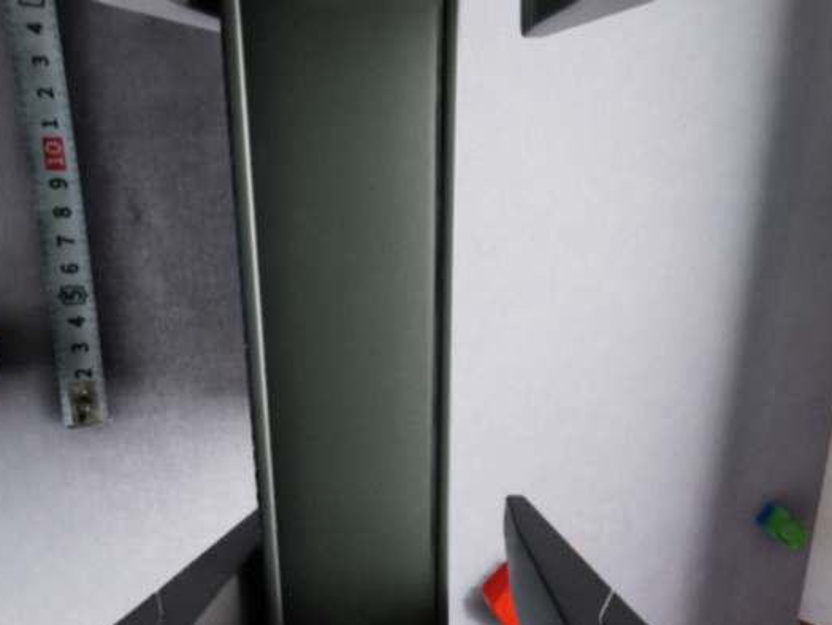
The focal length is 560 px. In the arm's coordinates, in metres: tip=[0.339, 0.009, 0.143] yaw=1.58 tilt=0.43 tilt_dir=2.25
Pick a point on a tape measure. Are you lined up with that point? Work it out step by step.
Tape measure: pixel (57, 149)
Going straight down, the gripper lands at: (340, 395)
Error right in the picture ≈ -0.085 m
Error up in the picture ≈ 0.082 m
Picture right, in the arm's axes = (cos(yaw), sin(yaw)) = (cos(1.58), sin(1.58)) = (-0.009, 1.000)
Picture up, in the arm's axes = (-sin(yaw), cos(yaw)) = (-1.000, -0.009)
Move = error right · picture right + error up · picture up = -0.085 · (-0.009, 1.000) + 0.082 · (-1.000, -0.009) = (-0.081, -0.086) m
New position = tip + move = (0.339, 0.009) + (-0.081, -0.086) = (0.258, -0.077) m
Length of the move = √((-0.081)² + (-0.086)²) = 0.118 m
Lined up (within 0.02 m)? 0.118 ≥ 0.02, so no
